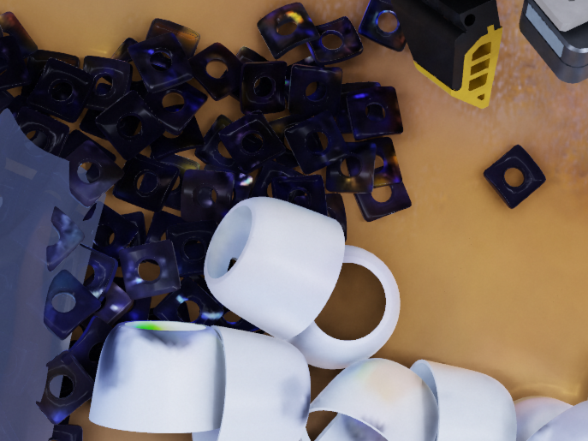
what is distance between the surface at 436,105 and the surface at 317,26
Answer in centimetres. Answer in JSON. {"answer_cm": 7.9}
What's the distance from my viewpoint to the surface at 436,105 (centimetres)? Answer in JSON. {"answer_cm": 67.5}
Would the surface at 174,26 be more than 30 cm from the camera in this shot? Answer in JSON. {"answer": true}
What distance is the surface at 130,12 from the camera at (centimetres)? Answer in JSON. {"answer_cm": 66.0}
